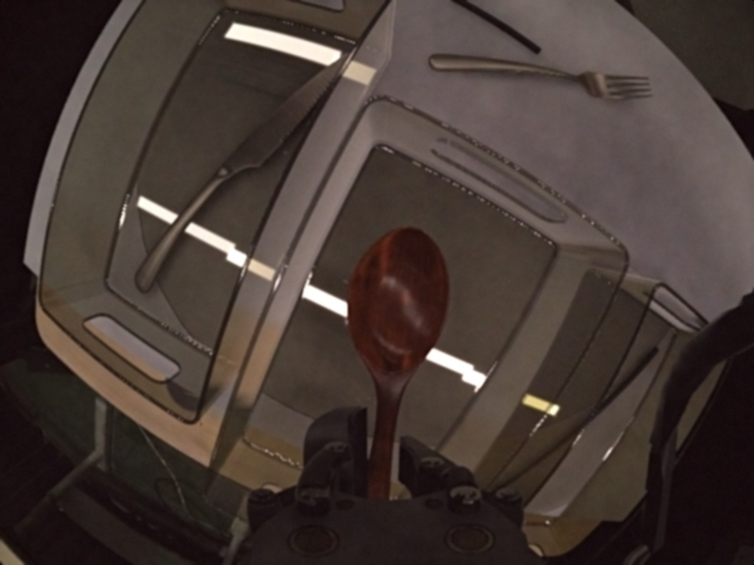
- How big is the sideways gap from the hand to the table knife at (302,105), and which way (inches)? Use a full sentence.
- The side-to-side move that centers the gripper on the table knife is 2.0 inches to the left.
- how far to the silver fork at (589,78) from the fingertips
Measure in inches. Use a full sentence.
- The silver fork at (589,78) is located 12.0 inches from the end effector's fingertips.
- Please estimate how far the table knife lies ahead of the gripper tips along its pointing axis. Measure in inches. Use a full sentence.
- Along the gripper's pointing direction, the table knife lies ahead of the fingertips by 0.5 inches.
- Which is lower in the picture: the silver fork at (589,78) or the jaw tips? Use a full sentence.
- In the picture, the jaw tips appear lower than the silver fork at (589,78).
